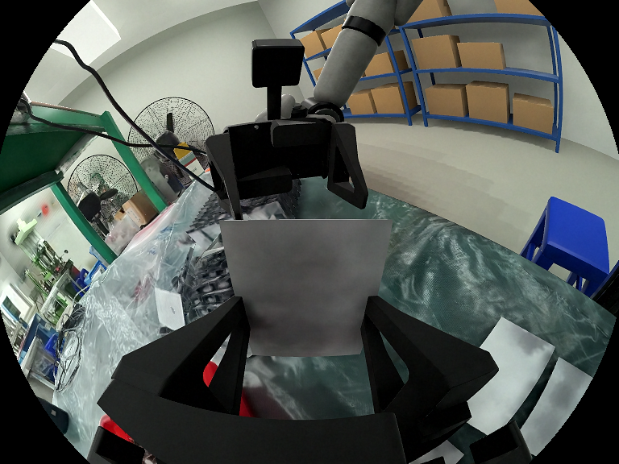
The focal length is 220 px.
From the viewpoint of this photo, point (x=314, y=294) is 0.094 m away.
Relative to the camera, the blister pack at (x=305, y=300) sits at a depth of 0.096 m.
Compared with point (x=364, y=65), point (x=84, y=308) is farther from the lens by 0.220 m.
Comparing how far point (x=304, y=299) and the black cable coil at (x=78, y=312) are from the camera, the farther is the black cable coil at (x=78, y=312).
